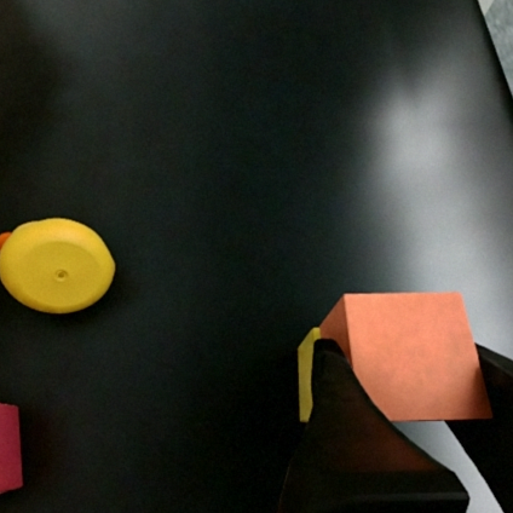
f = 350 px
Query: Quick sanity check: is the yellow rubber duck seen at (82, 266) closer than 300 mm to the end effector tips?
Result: yep
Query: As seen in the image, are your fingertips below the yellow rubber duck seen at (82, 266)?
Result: yep
